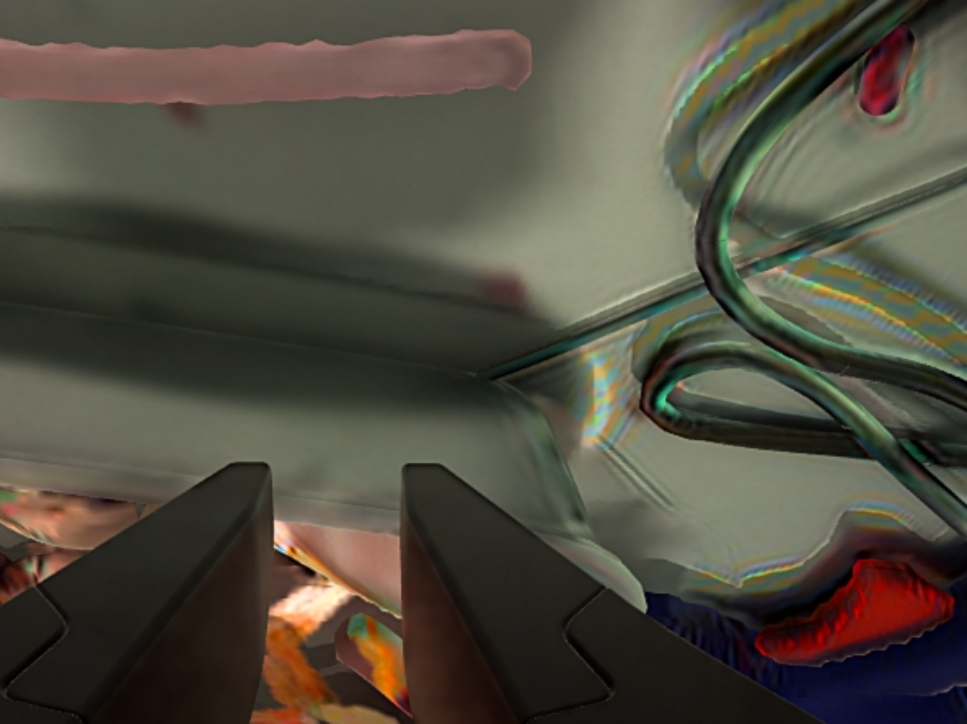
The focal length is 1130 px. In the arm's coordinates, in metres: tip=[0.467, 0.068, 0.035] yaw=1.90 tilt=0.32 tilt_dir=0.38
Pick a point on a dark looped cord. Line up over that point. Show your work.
Dark looped cord: at (884, 12)
Going straight down, the gripper lands at: (339, 108)
Offset right in the image: about 0.068 m
Offset up in the image: about 0.021 m
Image right, in the arm's axes = (cos(yaw), sin(yaw)) = (cos(1.90), sin(1.90)) = (-0.323, 0.946)
Image up, in the arm's axes = (-sin(yaw), cos(yaw)) = (-0.946, -0.323)
Move = offset right * image right + offset up * image up = 0.068 * (-0.323, 0.946) + 0.021 * (-0.946, -0.323) = (-0.042, 0.058) m
Goal = tip + move = (0.467, 0.068) + (-0.042, 0.058) = (0.425, 0.126) m
Length of the move = sqrt((-0.042)^2 + 0.058^2) = 0.072 m
Already lined up (within 0.02 m)? 0.072 >= 0.02, so no
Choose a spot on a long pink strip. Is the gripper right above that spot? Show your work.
Long pink strip: at (36, 72)
Going straight down, the gripper lands at: (339, 108)
Offset right in the image: about -0.039 m
Offset up in the image: about 0.011 m
Image right, in the arm's axes = (cos(yaw), sin(yaw)) = (cos(1.90), sin(1.90)) = (-0.323, 0.946)
Image up, in the arm's axes = (-sin(yaw), cos(yaw)) = (-0.946, -0.323)
Move = offset right * image right + offset up * image up = -0.039 * (-0.323, 0.946) + 0.011 * (-0.946, -0.323) = (0.002, -0.040) m
Goal = tip + move = (0.467, 0.068) + (0.002, -0.040) = (0.469, 0.028) m
Length of the move = sqrt(0.002^2 + (-0.040)^2) = 0.040 m
Lined up (within 0.02 m)? 0.040 >= 0.02, so no
